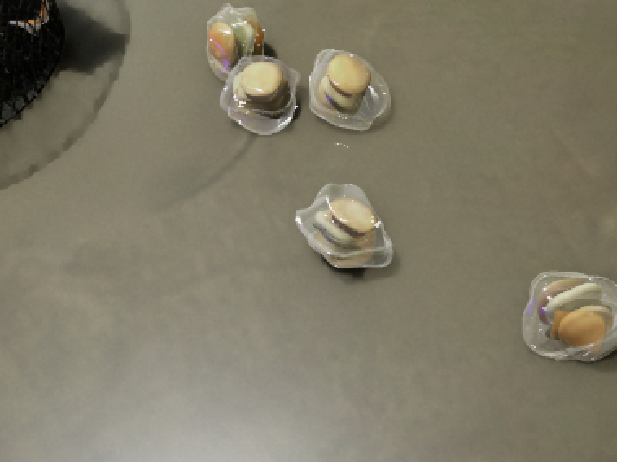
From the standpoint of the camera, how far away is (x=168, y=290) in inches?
17.33

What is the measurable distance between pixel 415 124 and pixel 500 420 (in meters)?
0.179

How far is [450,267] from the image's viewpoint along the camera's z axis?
1.407 ft

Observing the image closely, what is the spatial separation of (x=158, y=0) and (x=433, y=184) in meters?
0.244

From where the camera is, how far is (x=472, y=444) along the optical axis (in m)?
0.375

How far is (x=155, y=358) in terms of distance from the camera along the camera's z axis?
0.418m

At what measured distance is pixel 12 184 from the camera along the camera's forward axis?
496 millimetres

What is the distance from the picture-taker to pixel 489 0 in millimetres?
541

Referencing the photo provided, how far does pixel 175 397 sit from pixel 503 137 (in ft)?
0.732

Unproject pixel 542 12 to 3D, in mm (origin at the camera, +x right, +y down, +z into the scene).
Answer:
(143, -133, 529)

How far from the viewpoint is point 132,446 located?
0.392 metres

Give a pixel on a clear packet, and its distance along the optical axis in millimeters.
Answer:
[367, 239], 413 millimeters

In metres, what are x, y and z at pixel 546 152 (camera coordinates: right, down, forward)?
(0.127, -0.042, 0.464)

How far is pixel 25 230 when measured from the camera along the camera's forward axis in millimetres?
475

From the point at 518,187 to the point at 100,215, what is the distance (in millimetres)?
225
